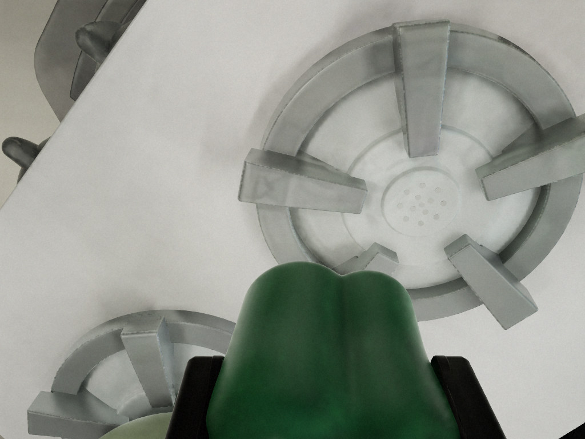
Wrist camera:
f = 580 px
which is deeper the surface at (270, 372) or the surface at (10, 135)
The surface at (10, 135).
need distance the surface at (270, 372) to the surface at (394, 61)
Approx. 0.143m.
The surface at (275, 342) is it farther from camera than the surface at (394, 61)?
No.
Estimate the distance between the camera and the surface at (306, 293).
Approx. 0.112m.
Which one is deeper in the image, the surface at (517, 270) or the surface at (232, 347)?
The surface at (517, 270).
